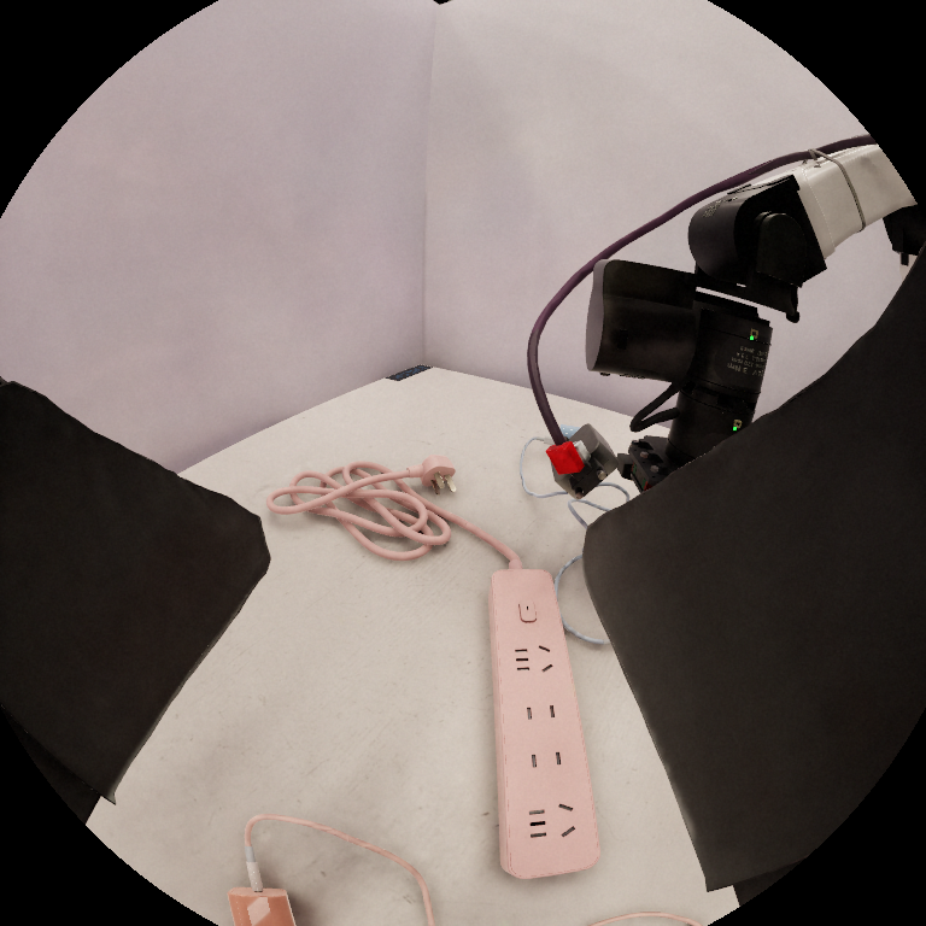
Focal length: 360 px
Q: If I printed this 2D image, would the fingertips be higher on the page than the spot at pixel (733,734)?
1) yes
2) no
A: 1) yes
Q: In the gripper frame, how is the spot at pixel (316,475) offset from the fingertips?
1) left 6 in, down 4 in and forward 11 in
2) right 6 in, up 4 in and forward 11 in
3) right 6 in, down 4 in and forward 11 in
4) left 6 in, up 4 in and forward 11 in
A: 1) left 6 in, down 4 in and forward 11 in
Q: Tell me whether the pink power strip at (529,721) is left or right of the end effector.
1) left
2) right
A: 2) right
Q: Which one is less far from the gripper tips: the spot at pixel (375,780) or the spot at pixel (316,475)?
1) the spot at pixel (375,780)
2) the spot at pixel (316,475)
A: 1) the spot at pixel (375,780)
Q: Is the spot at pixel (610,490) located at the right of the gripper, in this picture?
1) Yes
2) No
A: 1) Yes
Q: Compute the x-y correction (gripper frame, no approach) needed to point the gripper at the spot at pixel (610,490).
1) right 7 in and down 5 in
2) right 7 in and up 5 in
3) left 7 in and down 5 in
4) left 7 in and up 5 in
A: 1) right 7 in and down 5 in
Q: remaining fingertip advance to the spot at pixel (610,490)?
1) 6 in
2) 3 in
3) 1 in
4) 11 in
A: 4) 11 in
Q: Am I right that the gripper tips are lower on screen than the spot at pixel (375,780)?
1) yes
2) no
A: 2) no
